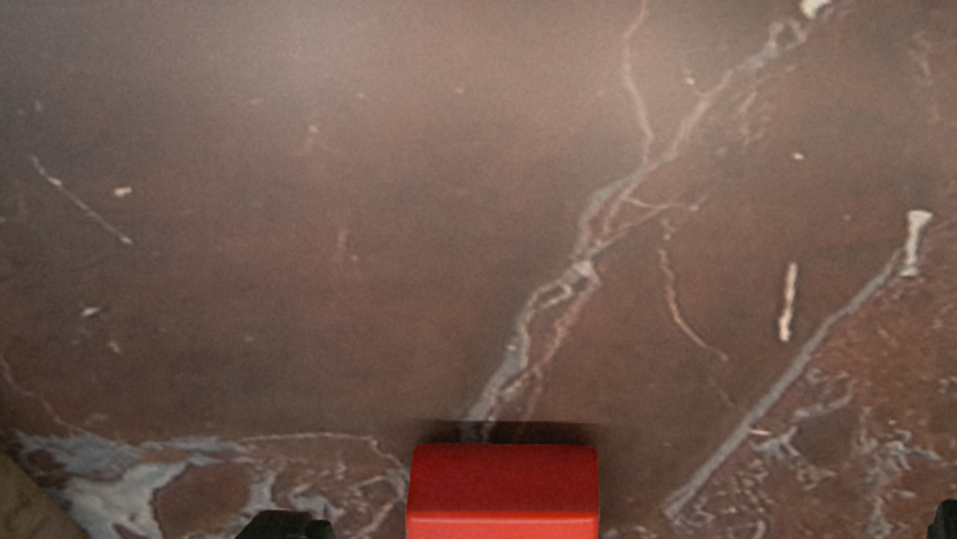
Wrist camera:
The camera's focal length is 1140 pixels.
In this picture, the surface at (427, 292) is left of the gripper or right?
Left.

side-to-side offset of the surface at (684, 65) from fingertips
Right: 8 mm.

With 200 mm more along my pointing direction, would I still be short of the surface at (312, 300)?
No.

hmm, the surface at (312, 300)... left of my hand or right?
Left.

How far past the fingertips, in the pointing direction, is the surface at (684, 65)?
74 mm.

